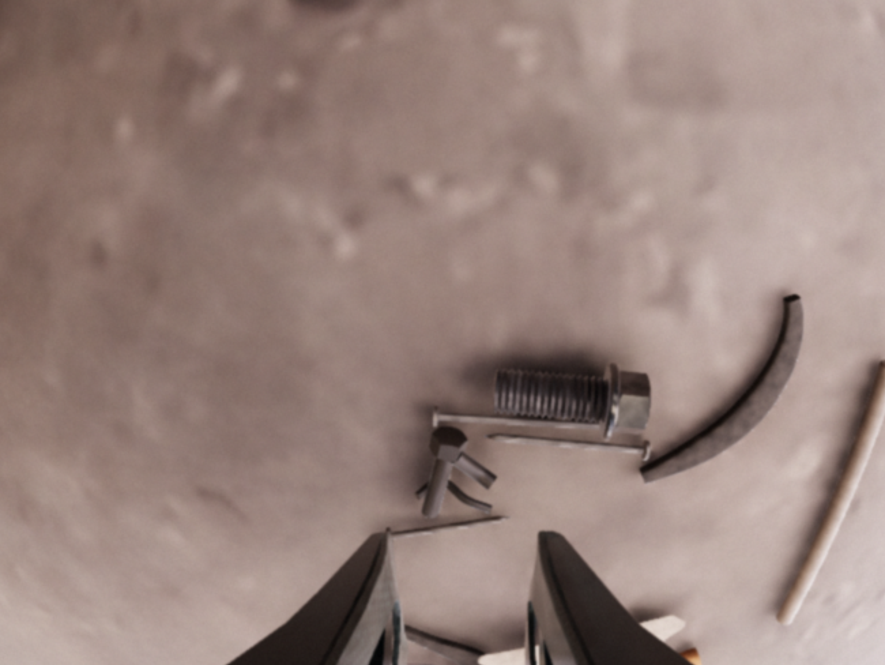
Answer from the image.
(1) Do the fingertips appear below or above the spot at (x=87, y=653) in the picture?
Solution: Above.
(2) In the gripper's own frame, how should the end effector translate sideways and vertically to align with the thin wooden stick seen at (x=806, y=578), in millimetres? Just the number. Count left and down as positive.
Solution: [-93, 31]
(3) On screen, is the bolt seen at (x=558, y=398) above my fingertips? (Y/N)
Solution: Y.
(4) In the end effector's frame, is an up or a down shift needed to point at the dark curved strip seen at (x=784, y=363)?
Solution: up
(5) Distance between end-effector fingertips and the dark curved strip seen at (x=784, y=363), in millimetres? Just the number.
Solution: 74
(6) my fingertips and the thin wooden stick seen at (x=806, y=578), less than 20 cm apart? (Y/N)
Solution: Y.
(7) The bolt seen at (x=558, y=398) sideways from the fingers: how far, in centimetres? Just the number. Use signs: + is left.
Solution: -1.7
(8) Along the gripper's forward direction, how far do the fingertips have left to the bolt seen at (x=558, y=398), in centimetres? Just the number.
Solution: 1.4
